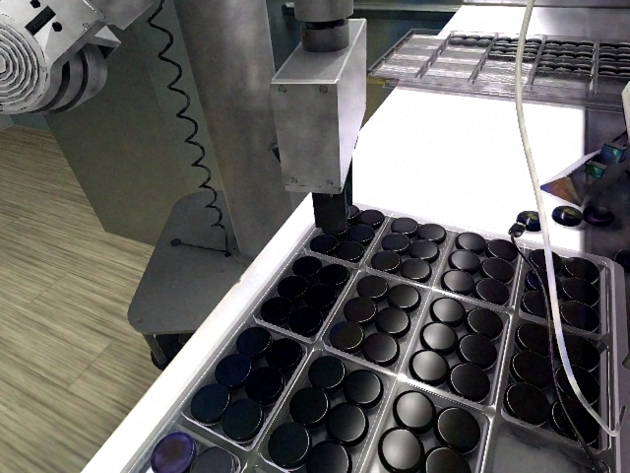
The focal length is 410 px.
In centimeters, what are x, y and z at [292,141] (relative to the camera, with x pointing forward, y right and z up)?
(28.4, -1.5, 6.5)

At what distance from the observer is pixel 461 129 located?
66.9 cm

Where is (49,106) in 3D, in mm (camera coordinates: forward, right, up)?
(309, -198, 97)

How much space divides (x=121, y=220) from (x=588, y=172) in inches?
67.05

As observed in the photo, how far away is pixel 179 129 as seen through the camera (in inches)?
52.04

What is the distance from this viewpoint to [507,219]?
492 mm

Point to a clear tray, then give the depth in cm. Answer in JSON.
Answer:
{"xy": [482, 62], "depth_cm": 82.8}

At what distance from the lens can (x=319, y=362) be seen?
337 mm

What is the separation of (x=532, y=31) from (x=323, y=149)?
1.019 meters

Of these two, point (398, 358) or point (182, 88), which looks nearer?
point (398, 358)

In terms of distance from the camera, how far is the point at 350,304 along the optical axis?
381mm

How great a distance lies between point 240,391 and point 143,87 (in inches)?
44.44

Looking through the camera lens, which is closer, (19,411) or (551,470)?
(551,470)

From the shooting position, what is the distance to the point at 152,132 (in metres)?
1.316

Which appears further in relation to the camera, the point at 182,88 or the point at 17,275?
the point at 17,275

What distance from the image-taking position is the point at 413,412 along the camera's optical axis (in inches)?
11.79

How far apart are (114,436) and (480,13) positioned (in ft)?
4.366

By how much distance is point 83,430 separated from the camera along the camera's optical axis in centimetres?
117.6
